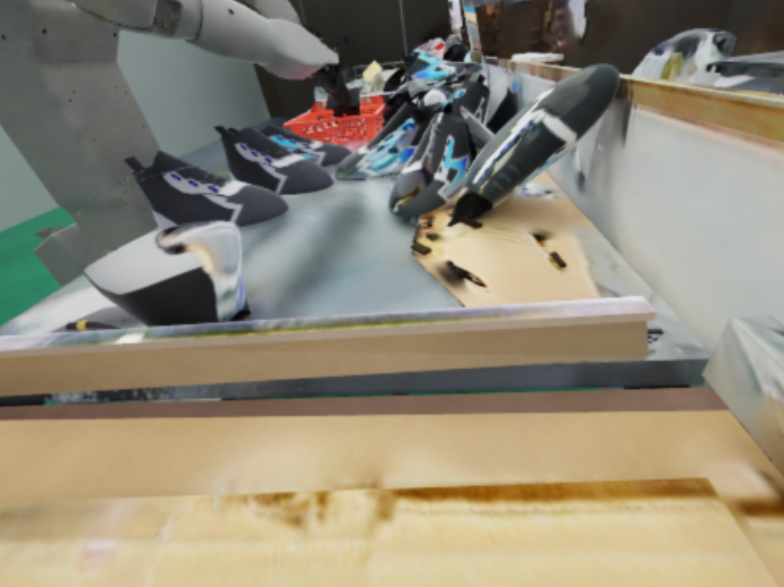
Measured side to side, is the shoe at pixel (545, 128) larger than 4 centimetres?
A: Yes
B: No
A
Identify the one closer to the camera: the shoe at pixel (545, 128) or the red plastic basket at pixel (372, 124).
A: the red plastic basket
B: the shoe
B
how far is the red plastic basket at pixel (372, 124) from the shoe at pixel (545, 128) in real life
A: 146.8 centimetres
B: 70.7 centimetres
B
